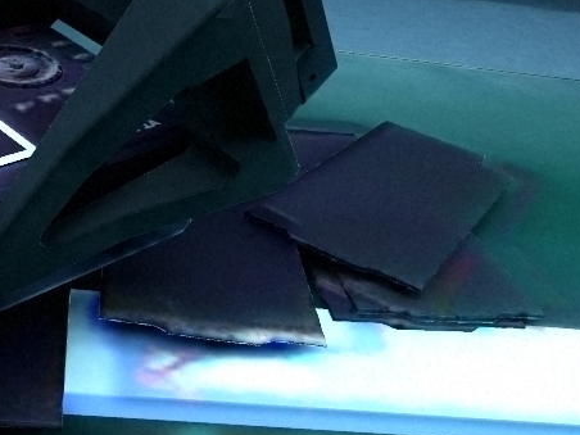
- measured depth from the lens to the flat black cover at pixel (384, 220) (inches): 12.7
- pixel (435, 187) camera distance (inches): 14.2
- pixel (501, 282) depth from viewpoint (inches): 12.1
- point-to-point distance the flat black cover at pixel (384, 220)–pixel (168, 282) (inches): 3.8
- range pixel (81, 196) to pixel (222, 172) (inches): 1.3
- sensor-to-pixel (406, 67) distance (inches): 21.0
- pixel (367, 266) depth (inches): 11.4
